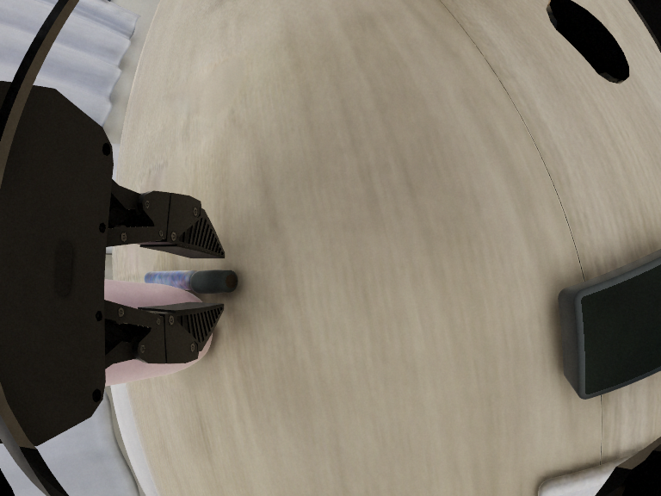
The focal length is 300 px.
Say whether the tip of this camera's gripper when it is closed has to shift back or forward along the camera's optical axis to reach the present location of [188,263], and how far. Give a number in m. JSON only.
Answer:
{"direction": "forward", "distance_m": 0.052}

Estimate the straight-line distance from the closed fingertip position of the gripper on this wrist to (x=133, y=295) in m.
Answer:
0.053

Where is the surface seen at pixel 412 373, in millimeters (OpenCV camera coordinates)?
(42, 64, 141)

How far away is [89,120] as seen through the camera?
57 millimetres

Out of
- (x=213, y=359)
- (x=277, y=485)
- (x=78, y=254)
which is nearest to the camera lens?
(x=78, y=254)

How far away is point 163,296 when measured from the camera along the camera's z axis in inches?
7.22

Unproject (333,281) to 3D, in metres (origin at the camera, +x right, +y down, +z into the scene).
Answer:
(0.002, 0.019, 0.171)

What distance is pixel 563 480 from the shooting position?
8.3cm

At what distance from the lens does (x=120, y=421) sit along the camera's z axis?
1.084 feet

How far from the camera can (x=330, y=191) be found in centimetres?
17.8

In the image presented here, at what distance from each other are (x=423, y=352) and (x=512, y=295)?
0.170 feet

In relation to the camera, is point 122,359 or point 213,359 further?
point 213,359

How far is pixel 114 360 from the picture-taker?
0.087 metres

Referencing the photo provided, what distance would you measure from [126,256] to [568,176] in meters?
0.449

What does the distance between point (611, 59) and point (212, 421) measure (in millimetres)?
290

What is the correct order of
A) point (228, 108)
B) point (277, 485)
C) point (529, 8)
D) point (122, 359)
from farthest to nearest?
point (228, 108) > point (277, 485) > point (529, 8) > point (122, 359)

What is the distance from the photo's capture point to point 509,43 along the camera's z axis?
12.5cm

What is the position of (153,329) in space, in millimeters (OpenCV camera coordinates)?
(-77, 35, 112)

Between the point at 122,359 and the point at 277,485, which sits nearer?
the point at 122,359

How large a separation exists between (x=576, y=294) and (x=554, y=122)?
0.089 meters

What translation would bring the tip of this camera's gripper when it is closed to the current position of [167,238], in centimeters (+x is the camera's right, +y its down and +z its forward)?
(1.0, -2.7, -7.1)

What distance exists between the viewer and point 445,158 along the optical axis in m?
0.143

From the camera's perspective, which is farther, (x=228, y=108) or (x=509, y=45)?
(x=228, y=108)

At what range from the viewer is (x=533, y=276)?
116 millimetres

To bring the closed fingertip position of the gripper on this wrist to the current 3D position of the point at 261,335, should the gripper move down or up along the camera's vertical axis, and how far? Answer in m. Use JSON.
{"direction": "down", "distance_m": 0.036}

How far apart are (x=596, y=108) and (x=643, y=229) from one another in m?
0.065

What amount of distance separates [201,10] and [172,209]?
0.433m
